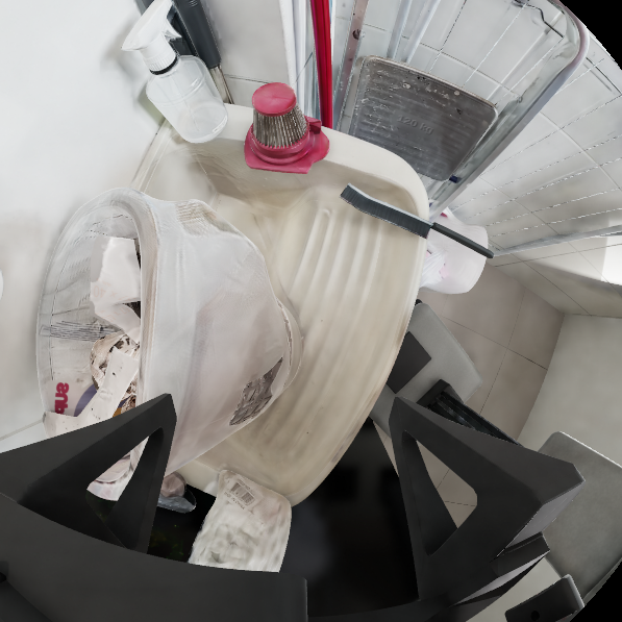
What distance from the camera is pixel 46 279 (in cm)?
22.8

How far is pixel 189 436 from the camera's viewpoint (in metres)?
0.16

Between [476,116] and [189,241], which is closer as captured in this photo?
[189,241]

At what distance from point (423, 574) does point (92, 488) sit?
9.55 inches

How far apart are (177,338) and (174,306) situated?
0.056 ft

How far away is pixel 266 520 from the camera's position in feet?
1.02

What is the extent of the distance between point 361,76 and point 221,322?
0.50 metres

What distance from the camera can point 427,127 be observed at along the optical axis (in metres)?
0.47

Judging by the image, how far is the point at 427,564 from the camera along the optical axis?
0.210ft

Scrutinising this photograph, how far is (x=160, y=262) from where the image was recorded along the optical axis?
5.54 inches

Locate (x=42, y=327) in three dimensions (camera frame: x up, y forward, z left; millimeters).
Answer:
(-18, 230, 304)

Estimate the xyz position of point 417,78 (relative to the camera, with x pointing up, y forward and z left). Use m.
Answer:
(0.395, 0.369, -0.196)

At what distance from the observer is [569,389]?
1061 mm

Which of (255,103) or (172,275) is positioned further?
(255,103)

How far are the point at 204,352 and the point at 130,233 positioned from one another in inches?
6.19

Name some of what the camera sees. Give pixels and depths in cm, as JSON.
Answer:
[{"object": "metal step ladder", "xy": [405, 109], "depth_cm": 44.7}, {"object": "red vacuum filter", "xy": [267, 147], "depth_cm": 31.3}, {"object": "black handle", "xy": [204, 44], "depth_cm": 23.3}]

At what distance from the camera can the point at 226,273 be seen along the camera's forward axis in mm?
196
